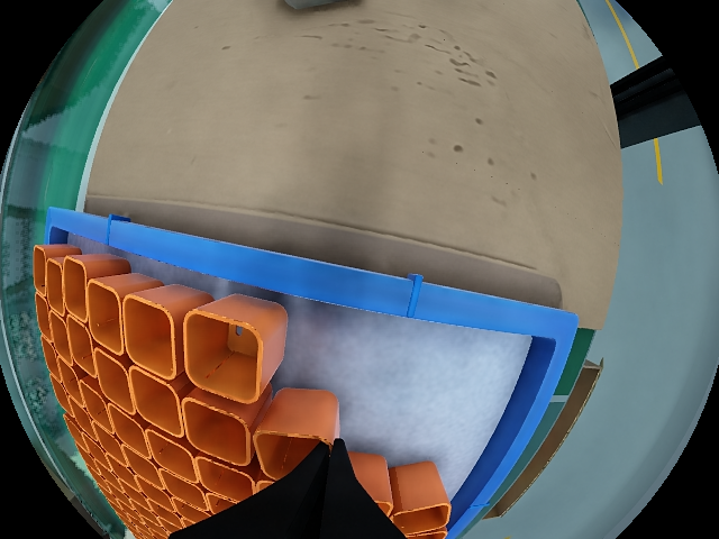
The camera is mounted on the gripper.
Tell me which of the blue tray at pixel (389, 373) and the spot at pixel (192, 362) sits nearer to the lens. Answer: The spot at pixel (192, 362).
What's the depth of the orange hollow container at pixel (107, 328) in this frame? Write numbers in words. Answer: Eighty-four millimetres.
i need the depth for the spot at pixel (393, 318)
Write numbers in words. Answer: One hundred ten millimetres.
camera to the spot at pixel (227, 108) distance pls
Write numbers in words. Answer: One hundred one millimetres.
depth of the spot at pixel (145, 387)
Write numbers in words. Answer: Eighty-five millimetres.
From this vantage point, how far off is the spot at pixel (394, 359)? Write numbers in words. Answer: One hundred twelve millimetres.
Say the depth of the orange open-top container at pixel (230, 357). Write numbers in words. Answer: One hundred three millimetres.
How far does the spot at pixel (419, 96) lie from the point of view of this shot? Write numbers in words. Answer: One hundred two millimetres.
